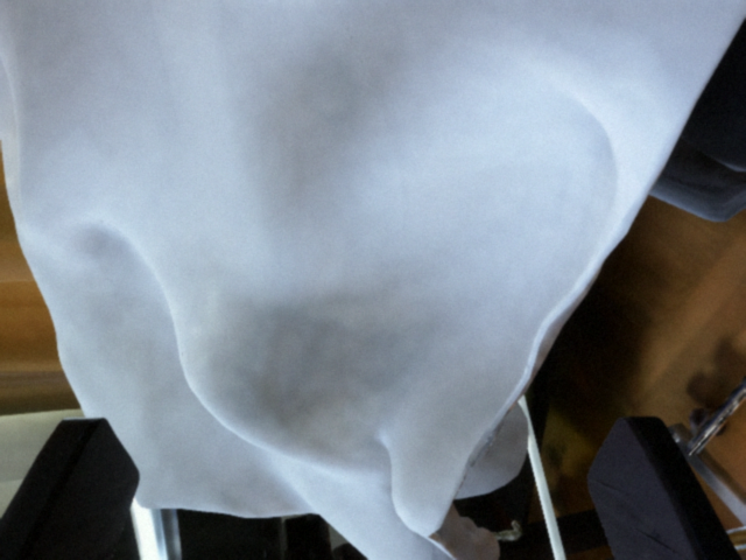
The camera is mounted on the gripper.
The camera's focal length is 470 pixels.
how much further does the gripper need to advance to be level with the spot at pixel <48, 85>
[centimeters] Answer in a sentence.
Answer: Along the gripper's pointing direction, the spot at pixel <48, 85> lies ahead of the fingertips by 2.2 centimeters.
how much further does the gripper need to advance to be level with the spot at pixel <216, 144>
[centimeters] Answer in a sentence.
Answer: Along the gripper's pointing direction, the spot at pixel <216, 144> lies ahead of the fingertips by 1.5 centimeters.
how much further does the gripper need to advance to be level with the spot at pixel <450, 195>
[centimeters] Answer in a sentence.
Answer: Along the gripper's pointing direction, the spot at pixel <450, 195> lies ahead of the fingertips by 1.1 centimeters.
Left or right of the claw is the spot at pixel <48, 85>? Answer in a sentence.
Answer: To bring the tool in line with the spot at pixel <48, 85>, nudge it left.
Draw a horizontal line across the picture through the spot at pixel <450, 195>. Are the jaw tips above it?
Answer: No.
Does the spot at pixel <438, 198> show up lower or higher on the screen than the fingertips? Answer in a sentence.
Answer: The spot at pixel <438, 198> is higher in the frame.
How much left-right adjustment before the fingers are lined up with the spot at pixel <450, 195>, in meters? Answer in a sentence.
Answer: Seen from the wrist camera, the spot at pixel <450, 195> is offset from the fingertips by 0.015 meters right.
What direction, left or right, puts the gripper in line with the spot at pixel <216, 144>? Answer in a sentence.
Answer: To line up with the spot at pixel <216, 144>, the gripper must shift left.
